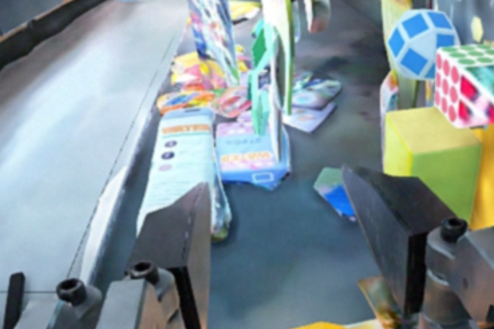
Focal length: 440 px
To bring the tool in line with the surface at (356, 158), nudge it right.
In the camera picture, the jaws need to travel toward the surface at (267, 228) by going down.
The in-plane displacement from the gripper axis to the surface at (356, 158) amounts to 13.5 centimetres to the right and 11.5 centimetres down.
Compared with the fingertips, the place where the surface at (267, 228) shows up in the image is lower.
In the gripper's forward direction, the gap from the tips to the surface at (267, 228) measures 25.0 centimetres.
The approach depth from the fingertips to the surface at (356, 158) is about 35.1 centimetres.
